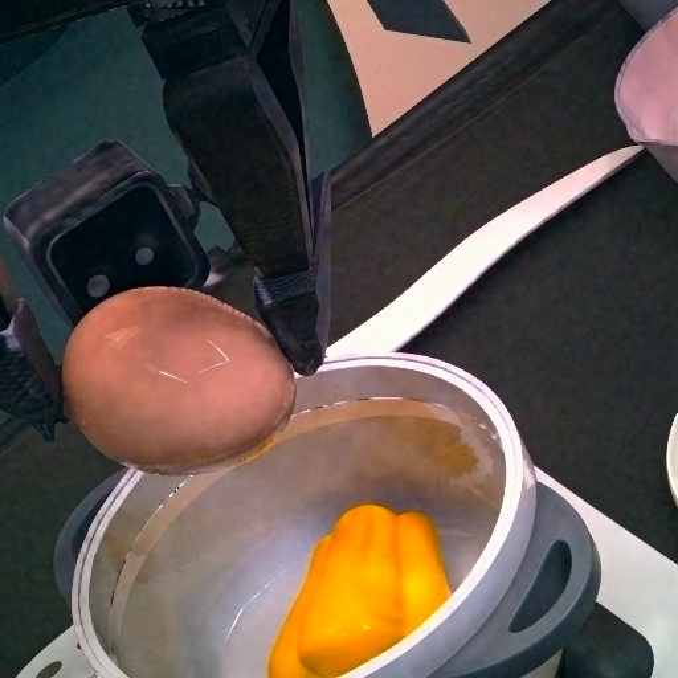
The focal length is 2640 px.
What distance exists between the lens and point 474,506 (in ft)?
2.231

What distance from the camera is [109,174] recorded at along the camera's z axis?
83.2cm

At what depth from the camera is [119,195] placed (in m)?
0.826

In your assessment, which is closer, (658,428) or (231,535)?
(231,535)

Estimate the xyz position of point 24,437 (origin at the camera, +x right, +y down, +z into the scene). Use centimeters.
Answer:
(-10.1, 3.2, 84.8)

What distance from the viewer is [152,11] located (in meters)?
0.513

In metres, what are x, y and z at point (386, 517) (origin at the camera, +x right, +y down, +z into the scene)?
(0.012, 0.046, 0.674)

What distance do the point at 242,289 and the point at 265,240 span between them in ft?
1.052

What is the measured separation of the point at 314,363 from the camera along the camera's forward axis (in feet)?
1.860

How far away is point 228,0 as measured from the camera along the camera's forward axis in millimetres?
511

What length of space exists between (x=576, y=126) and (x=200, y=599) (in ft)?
0.817

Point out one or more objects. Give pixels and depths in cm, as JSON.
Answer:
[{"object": "toy egg", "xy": [190, 399], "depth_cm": 55.6}]

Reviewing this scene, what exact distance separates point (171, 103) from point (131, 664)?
0.184 meters

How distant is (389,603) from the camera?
0.644 meters

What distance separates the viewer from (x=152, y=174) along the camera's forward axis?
0.828 meters

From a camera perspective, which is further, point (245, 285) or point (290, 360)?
point (245, 285)

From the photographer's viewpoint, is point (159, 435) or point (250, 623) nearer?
point (159, 435)

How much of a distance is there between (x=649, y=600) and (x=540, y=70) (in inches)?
11.31
